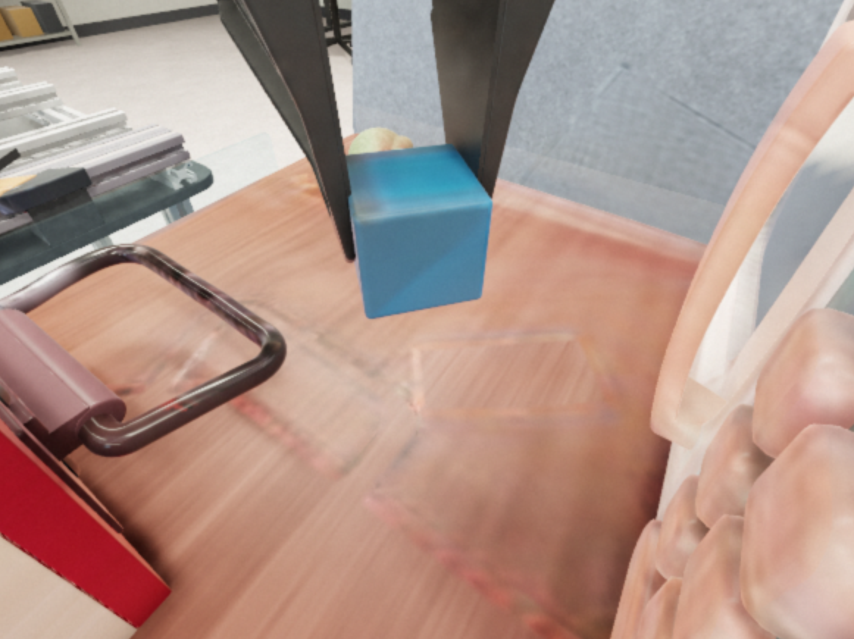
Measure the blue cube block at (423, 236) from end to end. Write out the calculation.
Physical size ≈ 4.2 cm
Endpoints: (414, 147), (431, 308)
Apparent size = √((431 − 414)² + (308 − 147)²) = 162 px
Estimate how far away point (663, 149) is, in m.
0.306
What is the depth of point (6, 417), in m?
0.086
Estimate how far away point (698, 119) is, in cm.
29.0
